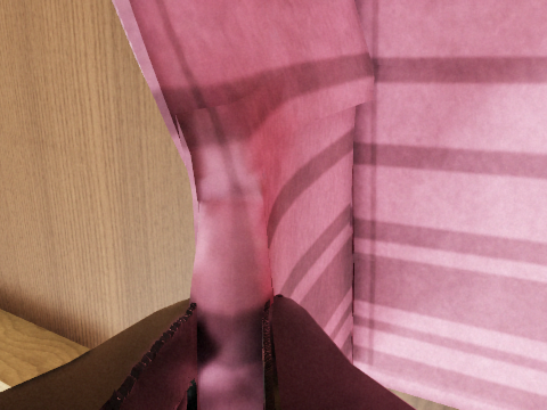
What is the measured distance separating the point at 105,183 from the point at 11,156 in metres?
0.068

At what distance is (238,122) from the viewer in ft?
0.292

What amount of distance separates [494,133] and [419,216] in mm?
34

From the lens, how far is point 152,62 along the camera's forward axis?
0.086 m

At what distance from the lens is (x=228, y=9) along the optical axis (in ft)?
0.346

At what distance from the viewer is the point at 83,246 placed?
0.915 ft

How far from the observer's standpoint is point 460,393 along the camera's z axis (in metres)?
0.184

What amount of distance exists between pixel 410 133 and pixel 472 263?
0.045 meters

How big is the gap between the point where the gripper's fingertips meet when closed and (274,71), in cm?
5.6

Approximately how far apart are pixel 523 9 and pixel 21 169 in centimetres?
24.8

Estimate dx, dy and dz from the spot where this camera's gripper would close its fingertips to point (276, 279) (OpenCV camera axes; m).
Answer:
(0.007, -0.005, 0.032)

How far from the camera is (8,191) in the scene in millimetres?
297

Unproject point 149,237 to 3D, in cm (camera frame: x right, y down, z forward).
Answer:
(-5.8, 1.5, 25.1)

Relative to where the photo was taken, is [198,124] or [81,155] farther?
[81,155]

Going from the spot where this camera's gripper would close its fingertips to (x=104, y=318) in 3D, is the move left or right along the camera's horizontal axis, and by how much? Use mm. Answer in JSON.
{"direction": "left", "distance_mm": 85}

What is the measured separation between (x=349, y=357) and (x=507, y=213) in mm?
83

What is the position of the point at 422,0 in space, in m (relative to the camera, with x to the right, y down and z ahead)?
(0.042, -0.057, 0.151)

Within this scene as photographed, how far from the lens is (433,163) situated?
16.3 centimetres

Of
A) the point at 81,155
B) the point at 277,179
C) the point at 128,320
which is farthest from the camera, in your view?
the point at 128,320

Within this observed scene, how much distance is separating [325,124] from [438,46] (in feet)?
0.134

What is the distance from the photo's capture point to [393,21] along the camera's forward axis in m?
0.157

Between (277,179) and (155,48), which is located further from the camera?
(277,179)

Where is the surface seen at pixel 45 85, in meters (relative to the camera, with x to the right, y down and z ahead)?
(-0.108, -0.056, 0.255)

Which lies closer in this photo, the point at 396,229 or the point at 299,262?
the point at 299,262

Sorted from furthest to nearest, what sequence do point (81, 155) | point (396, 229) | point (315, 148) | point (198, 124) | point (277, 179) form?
point (81, 155) → point (396, 229) → point (315, 148) → point (277, 179) → point (198, 124)

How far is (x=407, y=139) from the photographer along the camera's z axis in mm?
164

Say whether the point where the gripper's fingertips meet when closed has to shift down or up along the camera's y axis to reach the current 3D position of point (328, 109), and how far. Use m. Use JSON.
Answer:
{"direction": "up", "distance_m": 0.046}
